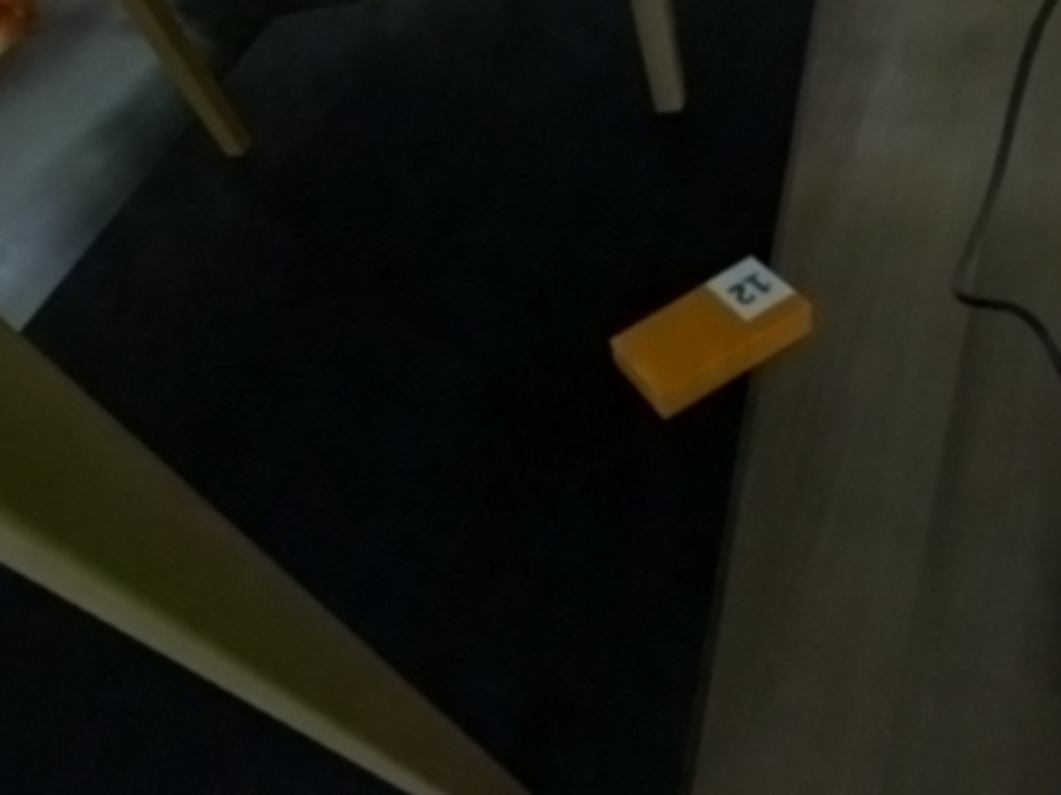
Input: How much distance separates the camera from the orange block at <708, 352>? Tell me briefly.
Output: The camera is 0.425 meters from the orange block at <708, 352>.
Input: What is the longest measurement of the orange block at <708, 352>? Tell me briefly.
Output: Best guess, 0.100 meters.
